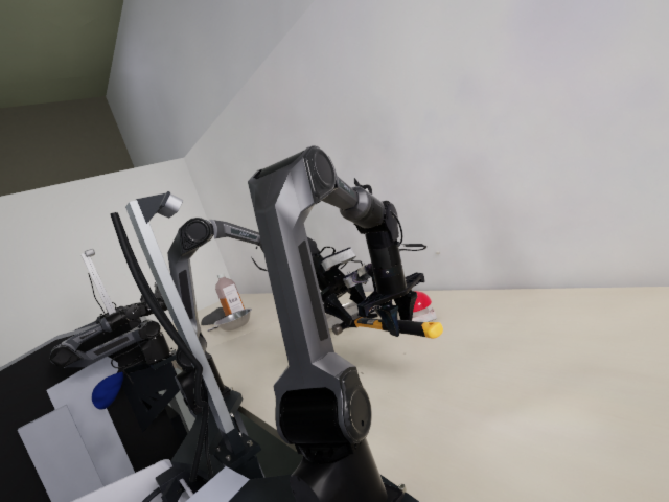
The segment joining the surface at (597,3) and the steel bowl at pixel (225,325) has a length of 154 centimeters.
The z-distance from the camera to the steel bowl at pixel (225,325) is 168 centimeters.
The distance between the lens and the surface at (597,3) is 72 centimeters.
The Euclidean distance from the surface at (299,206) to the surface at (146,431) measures 156 centimeters.
